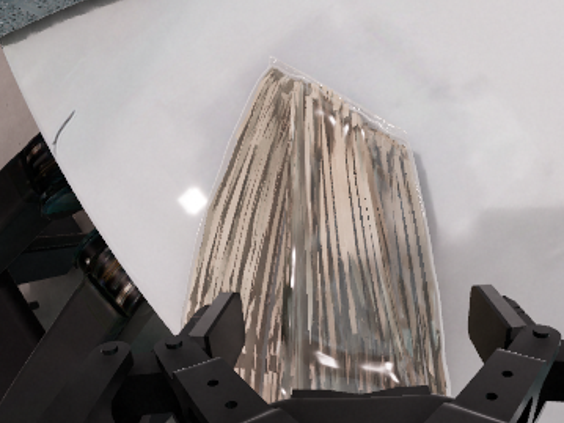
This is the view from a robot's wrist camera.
How much farther off is pixel (104, 153) than pixel (451, 321)? I need it in mm.
~37 millimeters

How much farther off is pixel (135, 60) than pixel (501, 125)? I need it in mm.
~39 millimeters

Does pixel (250, 43) sit beyond the 120 millimeters mark from the camera? Return a boolean.
true

Can you tell how far pixel (448, 246) is from the camera? I need it in mm.
~219 millimeters

What's the distance from my viewpoint to pixel (516, 175)? I need it in mm.
~211 millimeters

Next, the distance between pixel (451, 321) and pixel (250, 43). I need it in mm.
~211 millimeters

What is the Euclidean distance between pixel (448, 246) and pixel (516, 175)? I need it in mm.
~61 millimeters

If I drew a straight line from pixel (501, 125) to pixel (135, 60), how long would it be? I need it in mm.
~242 millimeters

